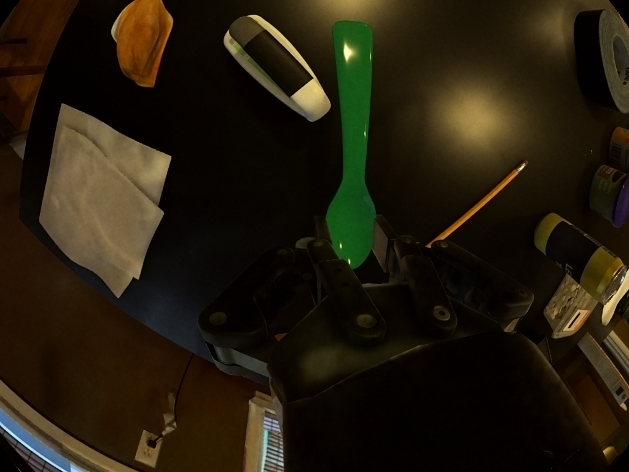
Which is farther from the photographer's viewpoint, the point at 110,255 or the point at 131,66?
the point at 110,255

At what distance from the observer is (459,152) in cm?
22.6

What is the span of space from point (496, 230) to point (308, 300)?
0.252m

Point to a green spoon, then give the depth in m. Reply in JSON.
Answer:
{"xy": [352, 217], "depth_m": 0.167}

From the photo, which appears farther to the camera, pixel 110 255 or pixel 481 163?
pixel 110 255

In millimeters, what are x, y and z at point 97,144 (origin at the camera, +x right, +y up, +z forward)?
(-232, 98, 198)

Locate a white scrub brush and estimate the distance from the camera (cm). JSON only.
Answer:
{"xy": [293, 82], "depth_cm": 14.1}

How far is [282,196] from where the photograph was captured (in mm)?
242

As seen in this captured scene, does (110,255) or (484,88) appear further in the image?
(110,255)

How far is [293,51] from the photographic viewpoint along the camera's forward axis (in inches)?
6.28

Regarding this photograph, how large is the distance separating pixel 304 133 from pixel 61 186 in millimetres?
312

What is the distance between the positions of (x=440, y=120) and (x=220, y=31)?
0.716 feet

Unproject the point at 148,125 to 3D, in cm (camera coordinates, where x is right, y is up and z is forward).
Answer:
(-16.0, 10.7, 20.0)

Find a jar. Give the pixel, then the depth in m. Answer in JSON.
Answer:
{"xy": [602, 196], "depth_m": 0.217}

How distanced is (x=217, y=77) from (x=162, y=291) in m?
0.259

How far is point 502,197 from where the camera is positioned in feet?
0.820

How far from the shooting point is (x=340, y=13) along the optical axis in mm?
165

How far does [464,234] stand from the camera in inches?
10.63

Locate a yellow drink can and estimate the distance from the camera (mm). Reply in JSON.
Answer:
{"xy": [565, 249], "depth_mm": 213}

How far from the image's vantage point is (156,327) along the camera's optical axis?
0.322 m

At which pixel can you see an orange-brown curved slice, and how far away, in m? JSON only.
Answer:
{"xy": [136, 32], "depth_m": 0.147}

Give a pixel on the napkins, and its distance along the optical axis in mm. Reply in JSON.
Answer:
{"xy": [109, 236], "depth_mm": 247}

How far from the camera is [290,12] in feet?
0.537
